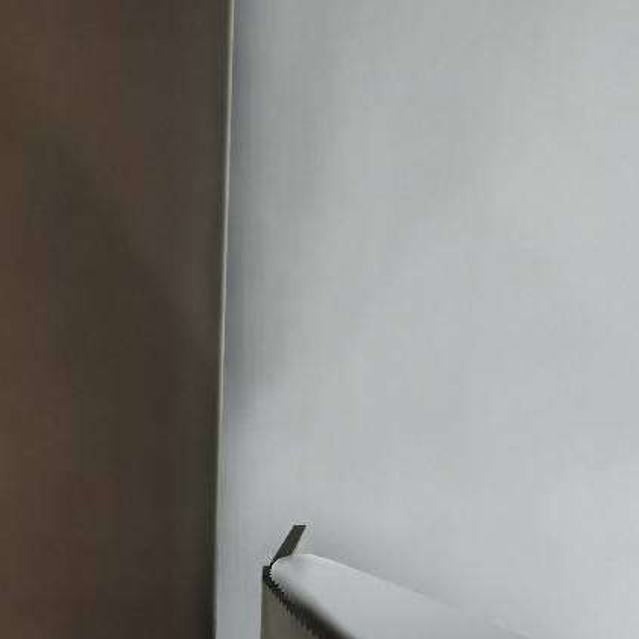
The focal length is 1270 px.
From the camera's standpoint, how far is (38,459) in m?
0.067

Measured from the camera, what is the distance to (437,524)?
95 millimetres

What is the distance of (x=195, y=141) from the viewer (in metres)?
0.063

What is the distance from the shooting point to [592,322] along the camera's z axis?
9.2cm

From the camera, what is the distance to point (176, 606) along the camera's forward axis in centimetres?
7.1

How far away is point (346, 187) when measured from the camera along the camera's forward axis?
8.6 cm

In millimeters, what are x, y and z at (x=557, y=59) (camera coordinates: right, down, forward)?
(15, -16, 85)

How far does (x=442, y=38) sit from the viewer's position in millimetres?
84

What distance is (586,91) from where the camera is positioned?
0.086 m

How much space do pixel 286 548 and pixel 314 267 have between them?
21 mm

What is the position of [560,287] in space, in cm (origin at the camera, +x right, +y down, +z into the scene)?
(1.6, -0.2, 9.0)

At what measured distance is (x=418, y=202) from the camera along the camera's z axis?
87mm

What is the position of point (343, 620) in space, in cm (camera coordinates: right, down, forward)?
(0.1, 1.3, 5.3)

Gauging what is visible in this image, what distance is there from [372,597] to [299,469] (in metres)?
0.034
